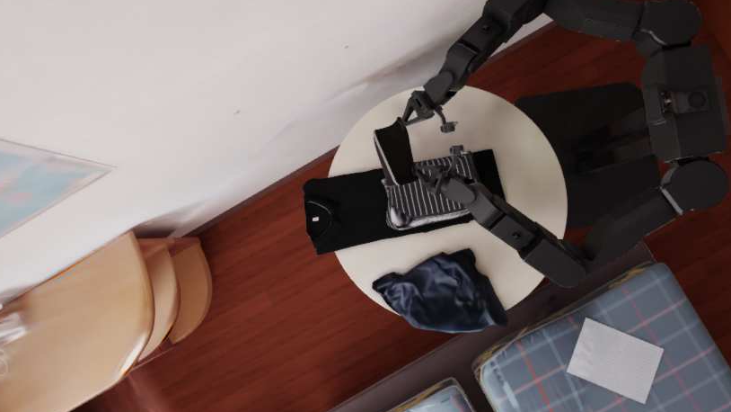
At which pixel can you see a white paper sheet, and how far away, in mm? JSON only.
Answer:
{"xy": [606, 369], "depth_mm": 1723}

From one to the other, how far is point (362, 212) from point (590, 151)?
3.679 ft

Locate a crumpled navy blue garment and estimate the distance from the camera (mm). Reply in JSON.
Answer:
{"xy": [435, 299], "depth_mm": 1574}

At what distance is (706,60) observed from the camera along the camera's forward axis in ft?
3.704

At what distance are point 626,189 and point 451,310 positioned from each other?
106.9 centimetres

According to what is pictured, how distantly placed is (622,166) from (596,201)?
0.187m

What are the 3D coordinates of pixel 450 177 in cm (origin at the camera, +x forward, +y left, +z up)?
(124.0, -22.2, 7.3)

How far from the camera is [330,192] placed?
1.628m

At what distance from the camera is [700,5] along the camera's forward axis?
7.523 ft

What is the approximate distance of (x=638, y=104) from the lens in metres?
2.067

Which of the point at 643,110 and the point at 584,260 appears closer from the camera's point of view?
the point at 584,260

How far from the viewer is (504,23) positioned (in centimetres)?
120.1

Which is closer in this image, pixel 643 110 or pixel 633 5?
pixel 633 5

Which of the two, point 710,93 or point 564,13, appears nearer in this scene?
point 710,93

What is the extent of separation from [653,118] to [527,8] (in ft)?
1.337

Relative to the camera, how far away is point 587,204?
2.059m

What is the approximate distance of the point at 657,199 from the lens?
1.161m

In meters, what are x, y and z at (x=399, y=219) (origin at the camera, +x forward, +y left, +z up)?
(1.535, -0.110, -0.042)

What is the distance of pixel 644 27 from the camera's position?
1154 millimetres
